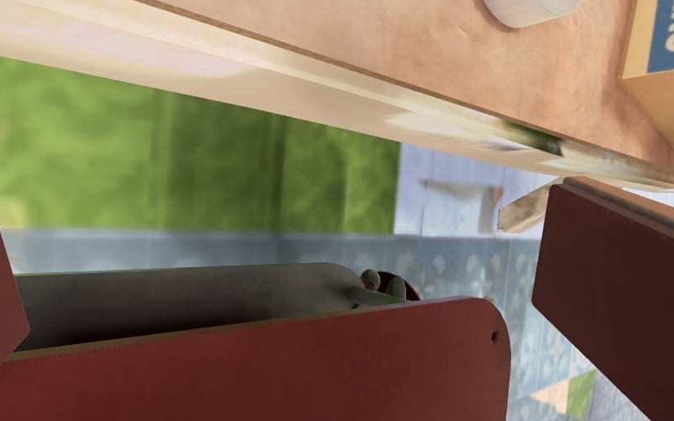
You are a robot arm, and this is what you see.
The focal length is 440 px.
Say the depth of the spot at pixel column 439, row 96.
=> 309 millimeters
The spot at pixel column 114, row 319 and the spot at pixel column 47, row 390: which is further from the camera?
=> the spot at pixel column 114, row 319
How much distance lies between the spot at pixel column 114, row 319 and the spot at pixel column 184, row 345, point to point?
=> 184 millimeters
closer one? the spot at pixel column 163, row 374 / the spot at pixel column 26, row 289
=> the spot at pixel column 163, row 374
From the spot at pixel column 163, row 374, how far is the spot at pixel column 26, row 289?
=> 185 millimeters
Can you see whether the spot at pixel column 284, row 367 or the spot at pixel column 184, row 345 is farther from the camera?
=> the spot at pixel column 284, row 367
